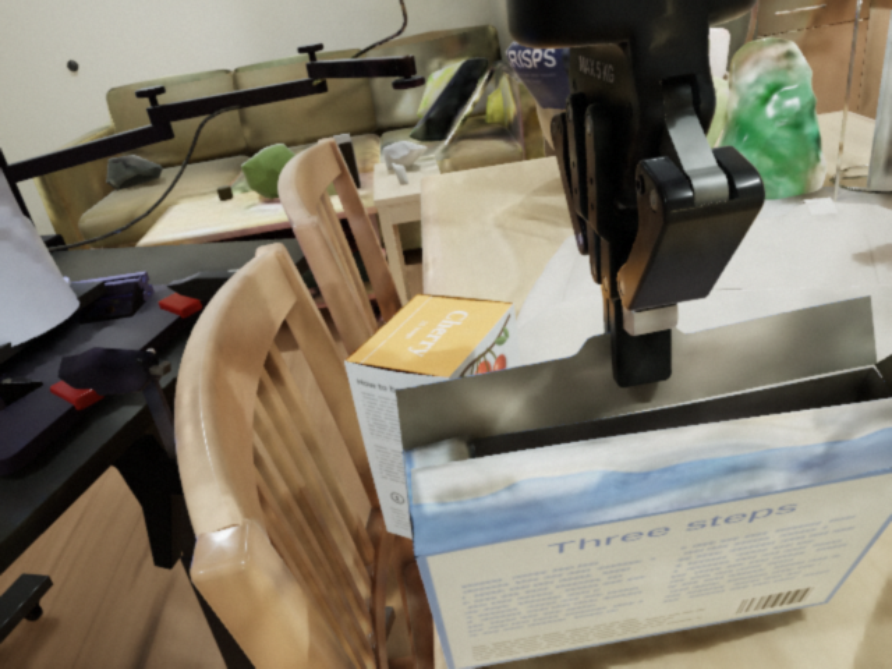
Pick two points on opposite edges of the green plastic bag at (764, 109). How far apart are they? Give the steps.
Physical size ≈ 21.3 cm
Edges: (754, 40), (779, 199)
Size in pixels = √((779 − 754)² + (199 − 40)²) = 161 px
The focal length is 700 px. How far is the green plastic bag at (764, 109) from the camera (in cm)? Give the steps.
Depth = focal length × physical size ÷ size in pixels = 700 × 21.3 ÷ 161 = 92.6 cm
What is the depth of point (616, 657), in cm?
35.6
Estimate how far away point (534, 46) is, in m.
0.208
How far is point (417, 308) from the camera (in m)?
0.442
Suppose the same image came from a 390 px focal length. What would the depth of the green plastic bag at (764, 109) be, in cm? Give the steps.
Depth = focal length × physical size ÷ size in pixels = 390 × 21.3 ÷ 161 = 51.6 cm
